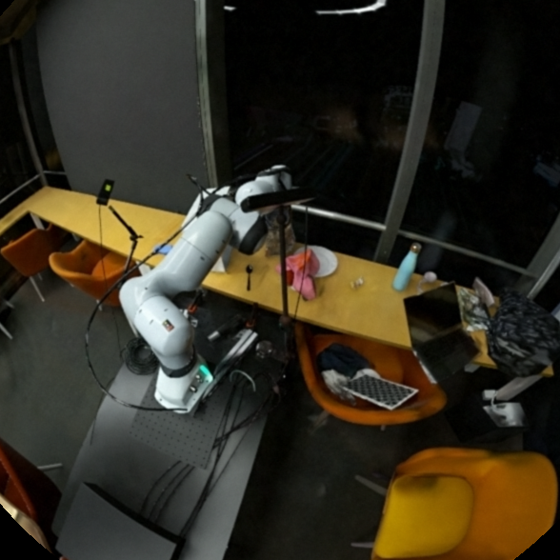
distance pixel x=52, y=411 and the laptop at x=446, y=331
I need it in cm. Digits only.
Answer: 255.2
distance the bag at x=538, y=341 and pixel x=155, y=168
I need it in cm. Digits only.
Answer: 235.8
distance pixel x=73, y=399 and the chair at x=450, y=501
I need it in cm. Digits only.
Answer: 232.8
